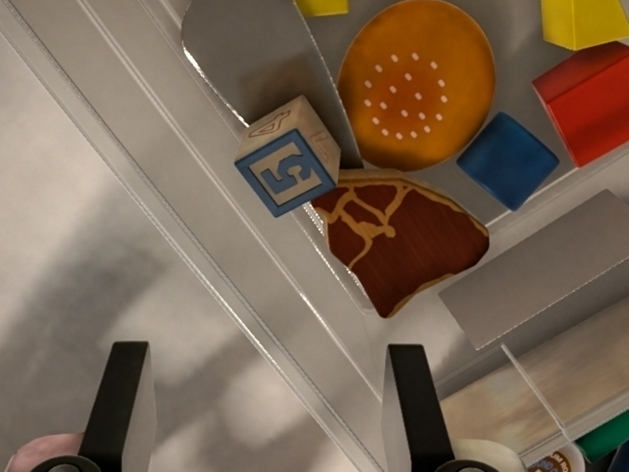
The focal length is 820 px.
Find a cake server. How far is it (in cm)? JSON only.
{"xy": [223, 29], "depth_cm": 31.7}
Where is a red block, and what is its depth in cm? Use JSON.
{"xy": [581, 109], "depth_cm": 32.7}
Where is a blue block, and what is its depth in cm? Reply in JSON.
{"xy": [495, 163], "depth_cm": 33.8}
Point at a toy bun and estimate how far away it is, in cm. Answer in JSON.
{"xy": [427, 115], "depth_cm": 33.6}
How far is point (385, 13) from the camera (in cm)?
32.4
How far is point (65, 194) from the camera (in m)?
0.352
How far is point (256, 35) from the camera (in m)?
0.317
